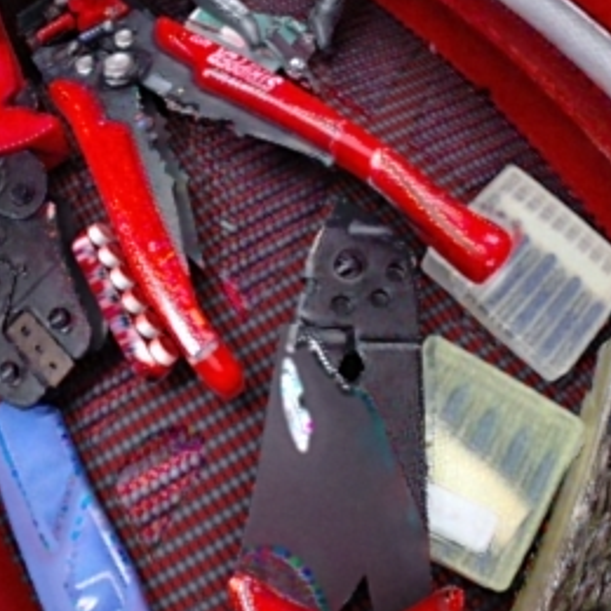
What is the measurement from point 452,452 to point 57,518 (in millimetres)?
101

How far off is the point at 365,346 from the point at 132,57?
123mm

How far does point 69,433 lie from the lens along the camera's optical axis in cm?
14.0

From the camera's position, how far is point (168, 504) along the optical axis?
0.13 m

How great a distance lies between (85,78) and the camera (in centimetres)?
17.5

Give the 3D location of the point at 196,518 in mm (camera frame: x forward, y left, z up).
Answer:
(132, 28, -54)

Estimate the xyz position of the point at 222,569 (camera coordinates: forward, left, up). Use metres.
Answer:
(0.127, 0.020, -0.066)

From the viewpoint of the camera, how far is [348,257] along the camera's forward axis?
14.3 centimetres

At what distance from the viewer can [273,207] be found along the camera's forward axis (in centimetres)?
17.1

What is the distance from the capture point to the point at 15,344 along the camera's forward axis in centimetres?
13.8

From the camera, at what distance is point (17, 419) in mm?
134

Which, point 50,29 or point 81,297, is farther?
point 50,29

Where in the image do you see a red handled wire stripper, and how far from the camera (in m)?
(271,111), 0.163 m

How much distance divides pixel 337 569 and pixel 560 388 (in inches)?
3.33

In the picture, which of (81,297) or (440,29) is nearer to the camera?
(81,297)

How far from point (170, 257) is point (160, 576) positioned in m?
0.08

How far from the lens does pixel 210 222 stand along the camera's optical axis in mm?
169

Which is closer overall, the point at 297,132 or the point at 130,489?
the point at 130,489

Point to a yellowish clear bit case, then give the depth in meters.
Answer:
[508, 492], 0.126 meters
